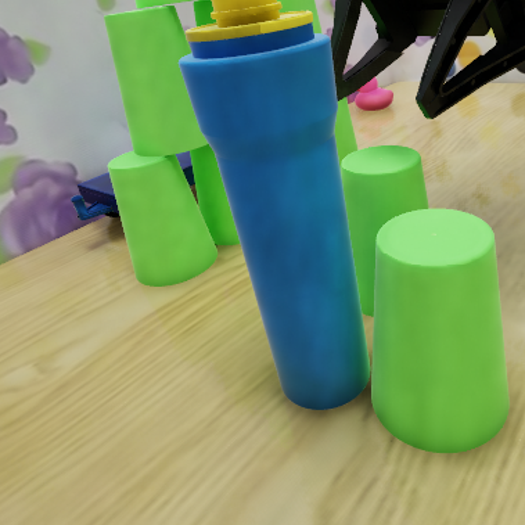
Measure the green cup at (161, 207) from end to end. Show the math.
Physical size: about 8.8 cm
Edge pixels: (148, 156), (181, 282)
Apparent size = sqrt((181 - 148)^2 + (282 - 156)^2) = 130 px
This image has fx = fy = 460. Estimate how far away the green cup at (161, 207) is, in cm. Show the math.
Depth = focal length * physical size / apparent size = 460 * 8.8 / 130 = 31.1 cm
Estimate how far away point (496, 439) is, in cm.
18.8
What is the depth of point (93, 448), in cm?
21.0
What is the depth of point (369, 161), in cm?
24.6
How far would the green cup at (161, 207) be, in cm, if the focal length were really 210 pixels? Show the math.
Depth = focal length * physical size / apparent size = 210 * 8.8 / 130 = 14.2 cm
